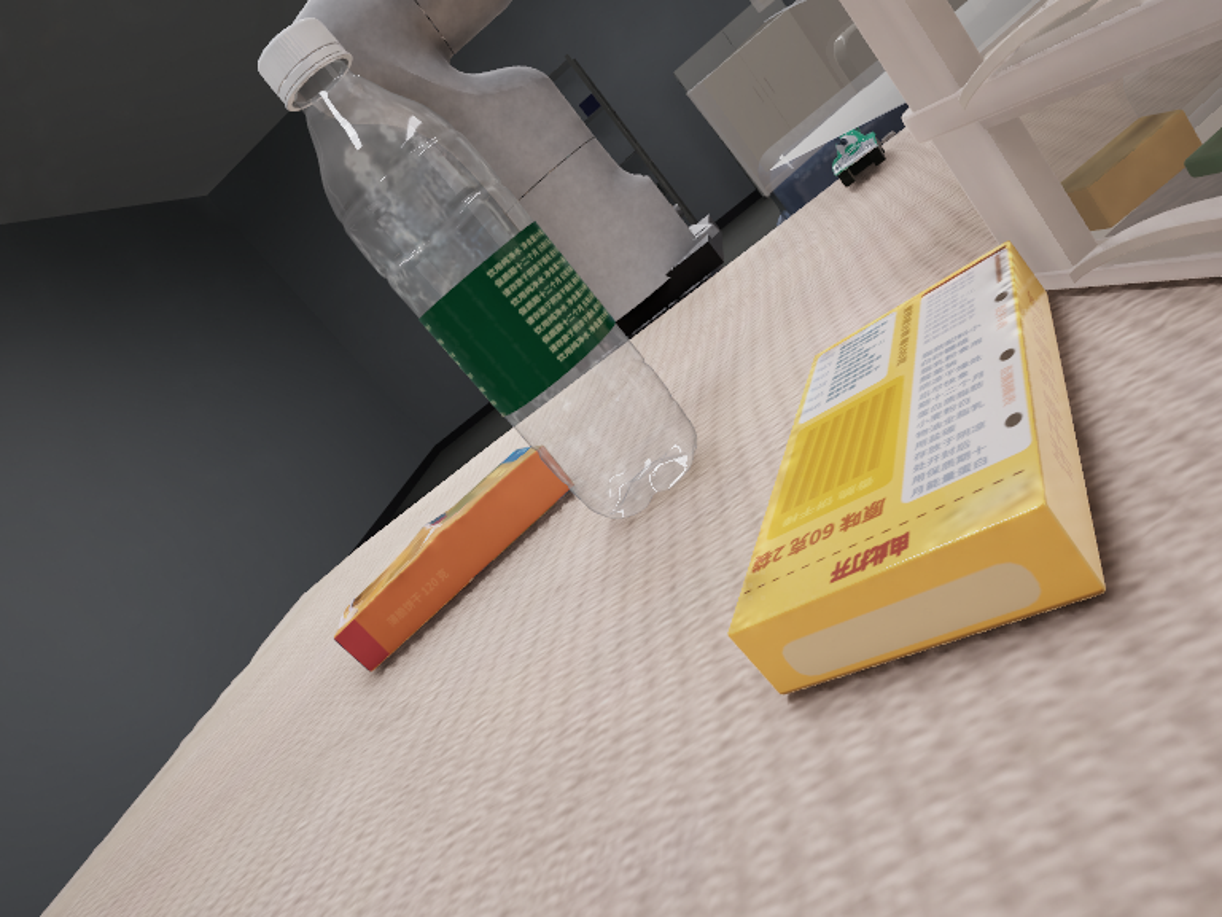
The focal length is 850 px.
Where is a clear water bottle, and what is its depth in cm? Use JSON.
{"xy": [524, 309], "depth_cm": 32.8}
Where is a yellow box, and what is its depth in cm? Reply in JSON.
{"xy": [972, 467], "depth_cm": 17.1}
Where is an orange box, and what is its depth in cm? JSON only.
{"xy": [408, 588], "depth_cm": 44.6}
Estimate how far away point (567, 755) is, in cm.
24.1
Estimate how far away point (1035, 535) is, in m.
0.150
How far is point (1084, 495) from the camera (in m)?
0.173
